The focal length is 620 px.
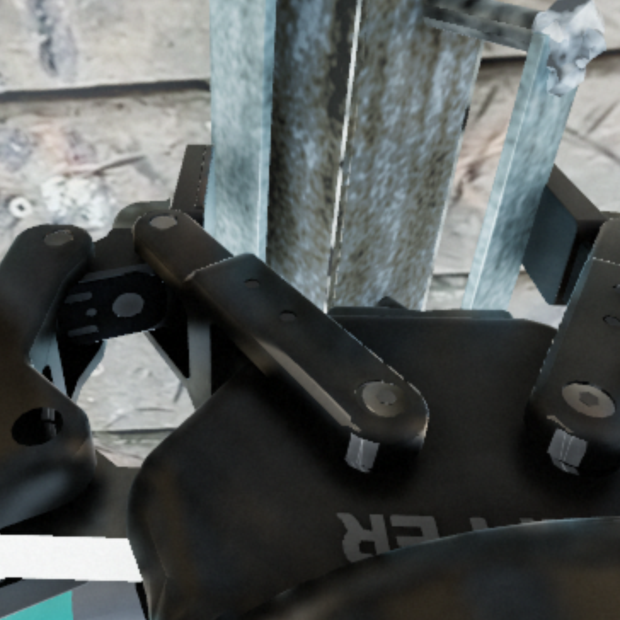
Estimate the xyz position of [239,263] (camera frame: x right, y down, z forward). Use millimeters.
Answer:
(-11, -8, 97)

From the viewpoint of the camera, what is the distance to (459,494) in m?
0.075

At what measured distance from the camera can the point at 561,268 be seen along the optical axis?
13.6 centimetres

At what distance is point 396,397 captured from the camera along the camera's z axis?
76mm

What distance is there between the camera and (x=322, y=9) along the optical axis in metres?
0.127

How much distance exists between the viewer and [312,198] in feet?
0.505

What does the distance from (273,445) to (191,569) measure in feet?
0.059

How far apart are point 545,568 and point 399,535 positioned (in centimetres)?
3.1

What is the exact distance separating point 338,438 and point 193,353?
0.038 meters

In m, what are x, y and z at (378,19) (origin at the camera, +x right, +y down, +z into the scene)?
(0.014, -0.060, 0.126)

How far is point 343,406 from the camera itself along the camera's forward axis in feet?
0.246

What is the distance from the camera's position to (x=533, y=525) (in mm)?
44

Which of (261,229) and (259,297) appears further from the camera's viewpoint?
(261,229)

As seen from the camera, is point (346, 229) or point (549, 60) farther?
point (346, 229)

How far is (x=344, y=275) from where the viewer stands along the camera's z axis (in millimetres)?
166

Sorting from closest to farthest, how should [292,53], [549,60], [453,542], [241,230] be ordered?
1. [453,542]
2. [549,60]
3. [292,53]
4. [241,230]

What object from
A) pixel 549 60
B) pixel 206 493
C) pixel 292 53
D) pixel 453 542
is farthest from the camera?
pixel 292 53

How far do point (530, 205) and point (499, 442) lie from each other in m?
0.077

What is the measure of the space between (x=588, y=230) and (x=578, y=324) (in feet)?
0.153

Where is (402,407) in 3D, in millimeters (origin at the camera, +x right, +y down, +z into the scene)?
(11, 11, 76)

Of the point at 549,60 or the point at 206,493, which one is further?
the point at 549,60

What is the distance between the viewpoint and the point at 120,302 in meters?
0.113

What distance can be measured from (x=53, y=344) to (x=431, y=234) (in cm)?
12.1
